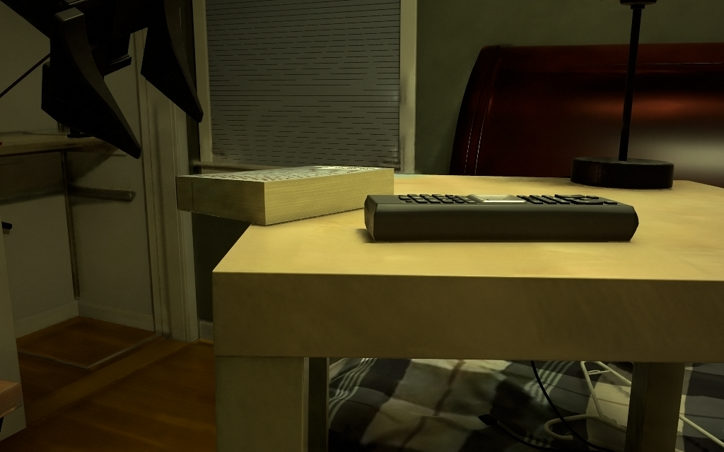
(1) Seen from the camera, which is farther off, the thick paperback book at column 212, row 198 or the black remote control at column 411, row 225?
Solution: the thick paperback book
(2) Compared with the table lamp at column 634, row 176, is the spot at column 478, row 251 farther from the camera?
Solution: no
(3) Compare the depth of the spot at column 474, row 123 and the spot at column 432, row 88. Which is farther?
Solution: the spot at column 432, row 88
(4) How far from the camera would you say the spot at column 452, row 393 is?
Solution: 113.6 cm
